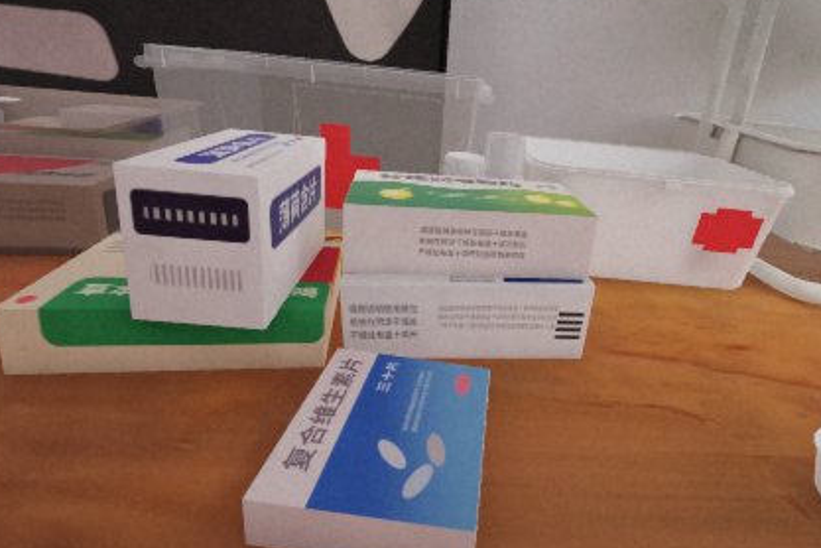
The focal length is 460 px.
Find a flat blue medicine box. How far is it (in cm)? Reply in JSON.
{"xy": [369, 479], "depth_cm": 16.1}
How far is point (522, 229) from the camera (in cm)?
25.5
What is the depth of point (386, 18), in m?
0.558
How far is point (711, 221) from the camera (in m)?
0.375
